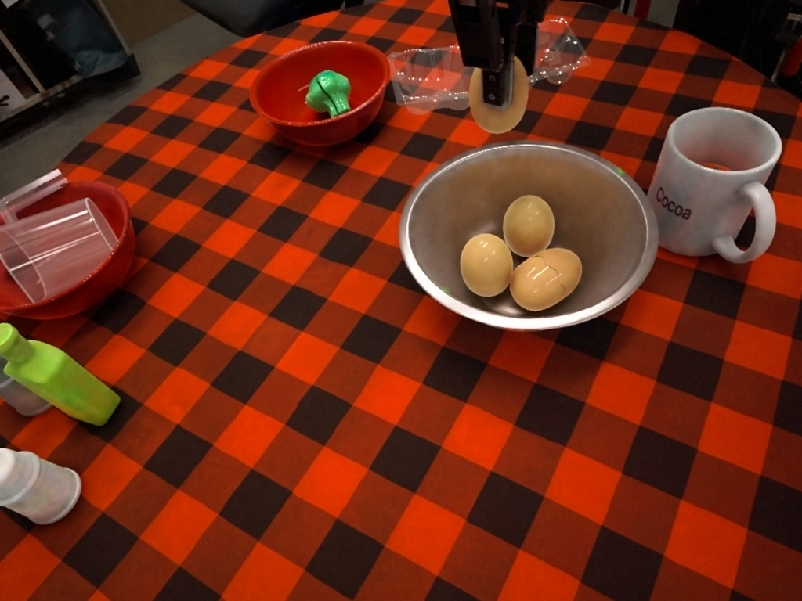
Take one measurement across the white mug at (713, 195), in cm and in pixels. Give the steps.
Actual size ≈ 12.3 cm
Edge pixels: (704, 255), (727, 108)
Size in pixels = √((727 − 704)² + (255 − 108)²) = 149 px
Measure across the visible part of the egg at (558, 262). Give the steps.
Actual size ≈ 3.9 cm
Edge pixels: (548, 248), (575, 286)
Size in pixels = √((575 − 548)² + (286 − 248)²) = 47 px
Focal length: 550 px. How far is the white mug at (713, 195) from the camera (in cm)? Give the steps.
Depth = focal length × actual size ÷ size in pixels = 550 × 12.3 ÷ 149 = 45.4 cm
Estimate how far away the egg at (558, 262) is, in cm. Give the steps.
Depth = focal length × actual size ÷ size in pixels = 550 × 3.9 ÷ 47 = 45.6 cm
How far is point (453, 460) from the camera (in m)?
0.410
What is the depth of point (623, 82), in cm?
64.4
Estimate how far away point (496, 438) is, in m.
0.416
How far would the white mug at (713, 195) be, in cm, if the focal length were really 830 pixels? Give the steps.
Depth = focal length × actual size ÷ size in pixels = 830 × 12.3 ÷ 149 = 68.5 cm
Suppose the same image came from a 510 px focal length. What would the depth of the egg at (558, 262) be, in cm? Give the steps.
Depth = focal length × actual size ÷ size in pixels = 510 × 3.9 ÷ 47 = 42.3 cm
